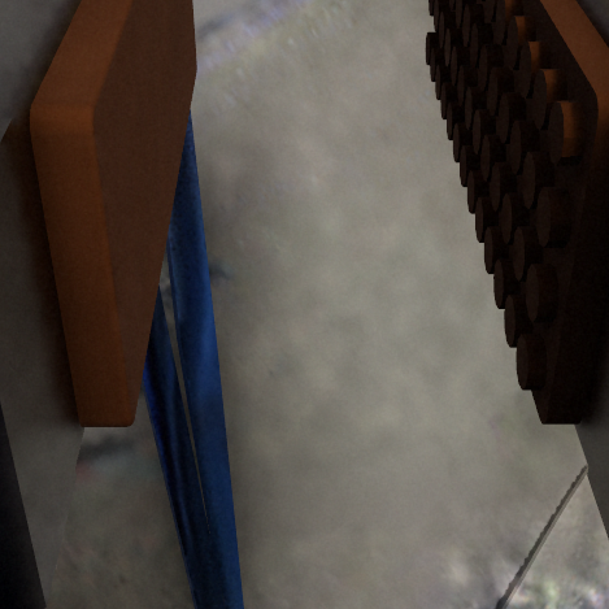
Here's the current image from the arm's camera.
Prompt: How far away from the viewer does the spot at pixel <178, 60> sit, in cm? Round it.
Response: 8

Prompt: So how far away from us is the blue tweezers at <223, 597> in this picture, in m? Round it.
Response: 0.17

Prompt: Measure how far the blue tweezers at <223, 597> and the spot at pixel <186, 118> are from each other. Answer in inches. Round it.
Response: 4

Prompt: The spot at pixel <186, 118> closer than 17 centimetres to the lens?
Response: Yes

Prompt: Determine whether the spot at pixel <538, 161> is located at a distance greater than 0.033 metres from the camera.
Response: Yes

